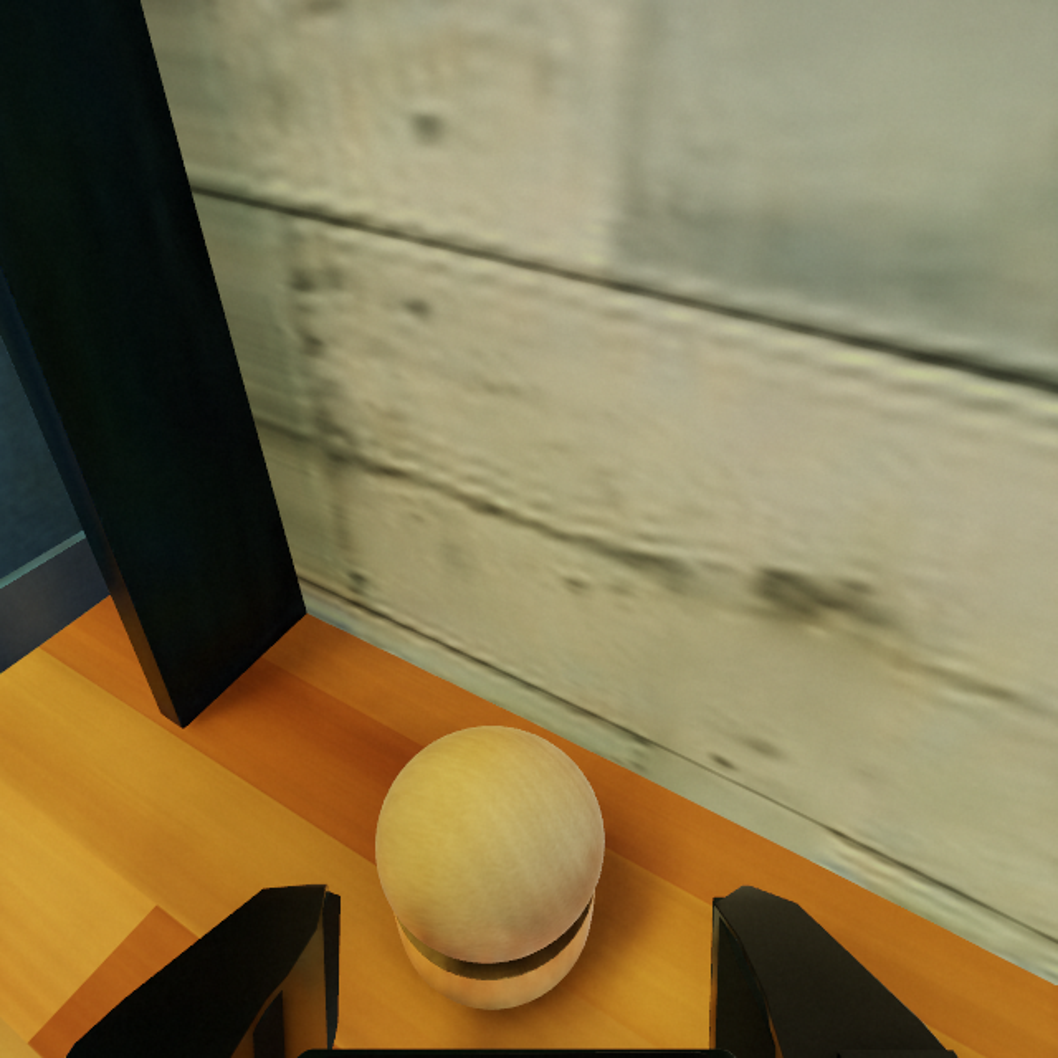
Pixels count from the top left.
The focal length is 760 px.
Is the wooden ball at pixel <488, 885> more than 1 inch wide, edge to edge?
Yes

